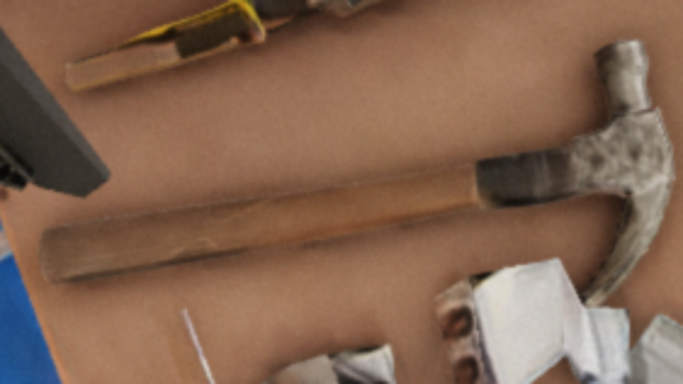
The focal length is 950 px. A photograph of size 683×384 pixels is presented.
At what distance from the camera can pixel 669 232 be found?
17.02 inches

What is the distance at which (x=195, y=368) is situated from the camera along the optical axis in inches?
18.69

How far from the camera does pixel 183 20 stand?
480mm

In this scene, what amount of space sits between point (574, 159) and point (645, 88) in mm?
42

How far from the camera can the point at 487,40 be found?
1.512 ft

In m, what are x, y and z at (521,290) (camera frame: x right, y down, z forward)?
(0.074, 0.041, 0.404)

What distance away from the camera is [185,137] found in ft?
1.609

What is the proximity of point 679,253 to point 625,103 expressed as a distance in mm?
70

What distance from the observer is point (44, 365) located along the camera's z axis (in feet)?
4.136

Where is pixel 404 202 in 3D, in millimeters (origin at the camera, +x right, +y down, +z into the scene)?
(28, 5, 438)

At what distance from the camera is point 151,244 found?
0.464 meters

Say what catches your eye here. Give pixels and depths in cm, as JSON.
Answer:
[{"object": "bent metal clip", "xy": [497, 314], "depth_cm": 40.9}]

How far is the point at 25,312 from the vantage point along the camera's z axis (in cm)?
127.6

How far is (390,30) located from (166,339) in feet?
0.626

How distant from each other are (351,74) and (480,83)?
0.205 ft
